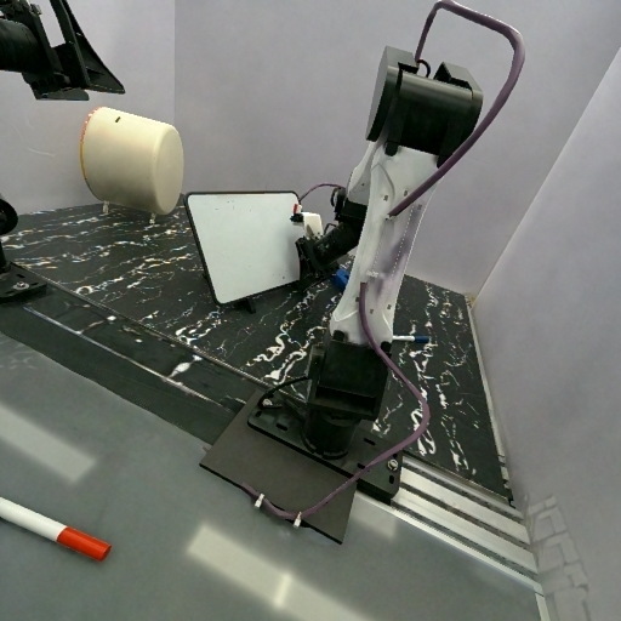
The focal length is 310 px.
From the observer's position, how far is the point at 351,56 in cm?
86.1

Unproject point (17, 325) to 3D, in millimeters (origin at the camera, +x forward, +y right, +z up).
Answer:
(448, -423, -22)

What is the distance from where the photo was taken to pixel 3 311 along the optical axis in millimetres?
465

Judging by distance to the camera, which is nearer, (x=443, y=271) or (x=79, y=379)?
(x=79, y=379)

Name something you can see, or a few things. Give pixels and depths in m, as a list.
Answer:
- cream drum (123, 175): 0.767 m
- marker (96, 546): 0.257 m

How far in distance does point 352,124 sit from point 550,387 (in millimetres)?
858

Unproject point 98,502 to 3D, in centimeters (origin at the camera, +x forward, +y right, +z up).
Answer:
(29.2, -19.9, -18.1)

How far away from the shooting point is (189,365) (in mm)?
468

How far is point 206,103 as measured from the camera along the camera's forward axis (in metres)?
1.047

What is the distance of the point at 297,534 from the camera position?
1.019ft

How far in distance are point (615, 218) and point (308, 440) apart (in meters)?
0.490

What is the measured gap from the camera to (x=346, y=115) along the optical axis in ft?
3.039

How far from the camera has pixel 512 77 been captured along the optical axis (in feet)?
0.714

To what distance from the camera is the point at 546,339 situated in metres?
0.475

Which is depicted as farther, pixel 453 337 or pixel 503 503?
pixel 453 337

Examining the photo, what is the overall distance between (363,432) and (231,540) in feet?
0.653

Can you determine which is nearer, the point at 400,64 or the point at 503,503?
the point at 400,64

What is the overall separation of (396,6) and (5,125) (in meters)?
0.980
